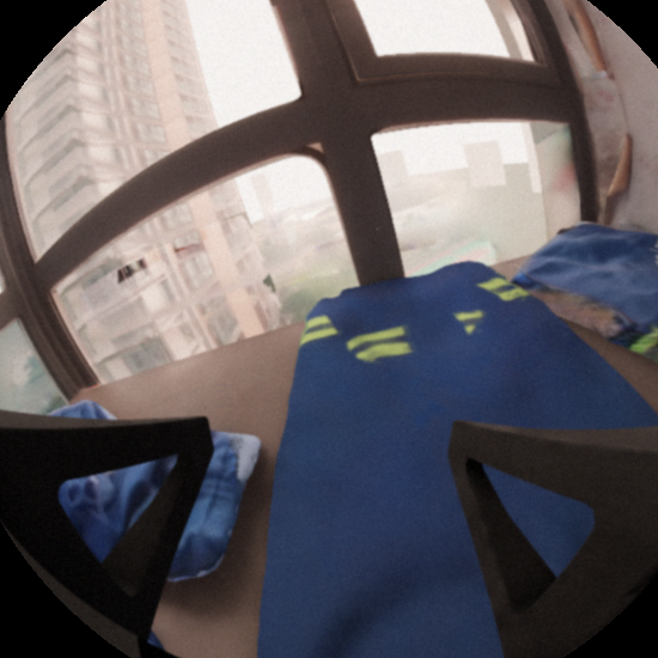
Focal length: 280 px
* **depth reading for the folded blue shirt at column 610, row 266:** 21 cm
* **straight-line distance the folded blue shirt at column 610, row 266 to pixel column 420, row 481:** 36 cm
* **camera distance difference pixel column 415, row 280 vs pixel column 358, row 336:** 9 cm
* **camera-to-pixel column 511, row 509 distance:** 11 cm
